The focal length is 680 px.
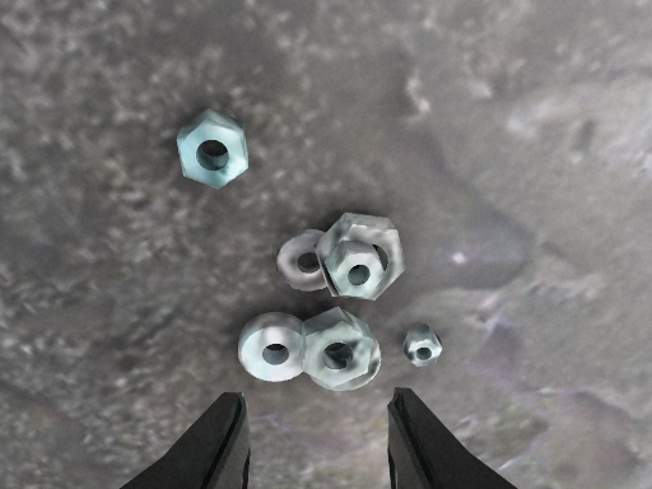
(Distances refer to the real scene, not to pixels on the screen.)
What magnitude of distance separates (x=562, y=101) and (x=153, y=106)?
10.4cm

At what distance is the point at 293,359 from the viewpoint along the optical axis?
20.1cm

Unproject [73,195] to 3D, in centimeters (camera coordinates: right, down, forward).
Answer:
(-6.7, -1.3, 18.1)

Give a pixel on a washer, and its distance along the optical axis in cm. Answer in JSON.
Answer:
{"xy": [279, 321], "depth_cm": 19.5}

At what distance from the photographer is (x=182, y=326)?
20.2 cm

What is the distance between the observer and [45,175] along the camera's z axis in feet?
0.58

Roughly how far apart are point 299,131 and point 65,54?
0.06 meters

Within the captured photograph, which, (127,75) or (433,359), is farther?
(433,359)

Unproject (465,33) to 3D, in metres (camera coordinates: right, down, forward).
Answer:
(0.034, -0.051, 0.166)

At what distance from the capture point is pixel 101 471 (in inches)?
9.02

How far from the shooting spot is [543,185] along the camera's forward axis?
18.6cm

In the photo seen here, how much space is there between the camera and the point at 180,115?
0.565ft

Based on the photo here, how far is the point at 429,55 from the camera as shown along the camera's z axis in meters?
0.17

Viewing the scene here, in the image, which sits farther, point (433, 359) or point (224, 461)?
point (433, 359)

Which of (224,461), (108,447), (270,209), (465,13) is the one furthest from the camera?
(108,447)

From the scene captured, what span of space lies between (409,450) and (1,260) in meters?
0.13

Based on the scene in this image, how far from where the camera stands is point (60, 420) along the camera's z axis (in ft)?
0.71

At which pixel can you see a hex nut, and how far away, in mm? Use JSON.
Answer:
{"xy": [321, 363], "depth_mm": 191}

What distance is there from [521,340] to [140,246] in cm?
11.8
